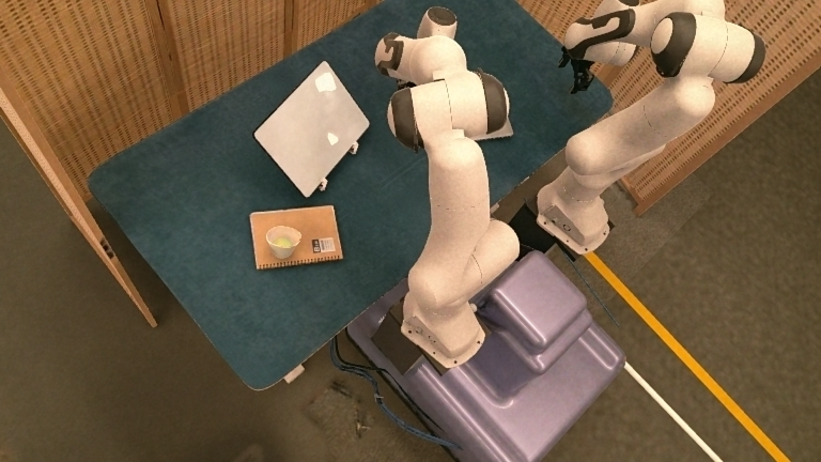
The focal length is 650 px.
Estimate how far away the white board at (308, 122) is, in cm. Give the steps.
True size ~ 22.3 cm
Edges: (284, 99), (344, 156)
Size in the image = sqrt((344 - 284)**2 + (156 - 99)**2) = 83 px
Distance = focal length * true size / size in the image = 650 * 22.3 / 83 = 174.6 cm
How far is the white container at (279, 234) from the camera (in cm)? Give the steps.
True size ~ 7.7 cm
Edges: (268, 231), (294, 249)
Size in the image = sqrt((294 - 268)**2 + (249 - 231)**2) = 32 px
Distance = focal length * true size / size in the image = 650 * 7.7 / 32 = 156.4 cm
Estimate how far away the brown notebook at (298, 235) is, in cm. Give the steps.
True size ~ 21.2 cm
Edges: (253, 241), (337, 231)
Size in the image = sqrt((337 - 253)**2 + (241 - 231)**2) = 85 px
Distance = focal length * true size / size in the image = 650 * 21.2 / 85 = 162.1 cm
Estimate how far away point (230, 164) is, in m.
1.706
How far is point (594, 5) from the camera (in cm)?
234.9
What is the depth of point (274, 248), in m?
1.575
